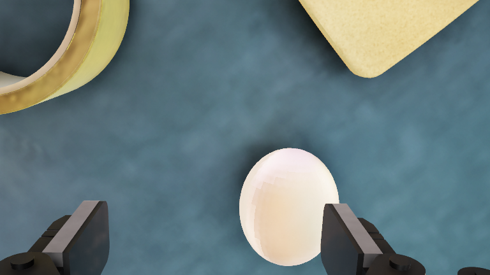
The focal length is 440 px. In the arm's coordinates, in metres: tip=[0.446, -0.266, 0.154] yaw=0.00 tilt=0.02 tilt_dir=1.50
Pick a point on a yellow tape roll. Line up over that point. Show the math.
Yellow tape roll: pixel (89, 44)
Where the gripper would land: (218, 155)
Error right in the picture ≈ -0.051 m
Error up in the picture ≈ 0.060 m
Picture right, in the arm's axes = (cos(yaw), sin(yaw)) = (cos(0.00), sin(0.00)) = (1.000, 0.000)
Picture up, in the arm's axes = (-sin(yaw), cos(yaw)) = (0.000, 1.000)
Move = error right * picture right + error up * picture up = -0.051 * (1.000, 0.000) + 0.060 * (0.000, 1.000) = (-0.051, 0.060) m
Target = tip + move = (0.446, -0.266) + (-0.051, 0.060) = (0.395, -0.206) m
Length of the move = sqrt((-0.051)^2 + 0.060^2) = 0.079 m
Lined up already (within 0.02 m)? 0.079 >= 0.02, so no
